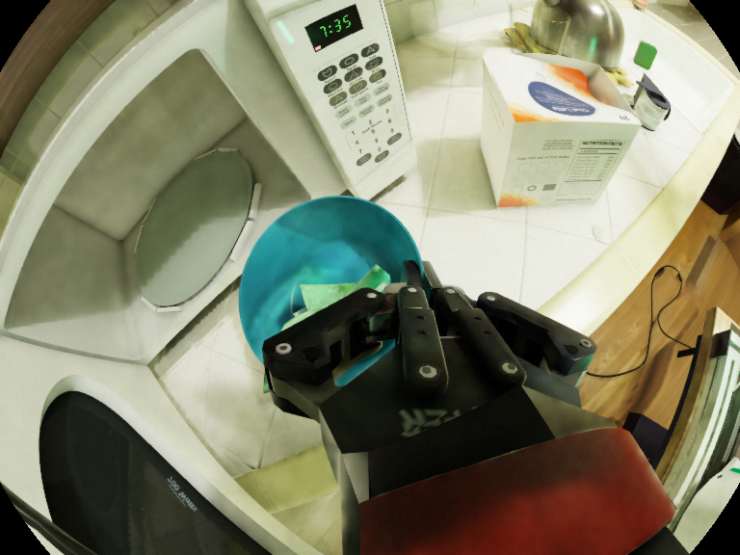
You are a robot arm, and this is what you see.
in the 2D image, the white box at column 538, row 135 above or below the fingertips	above
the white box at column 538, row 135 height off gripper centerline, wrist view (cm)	9.6 up
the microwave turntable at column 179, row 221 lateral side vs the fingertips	left
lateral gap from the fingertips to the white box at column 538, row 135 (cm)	10.3 right
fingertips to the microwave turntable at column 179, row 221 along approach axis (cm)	18.6
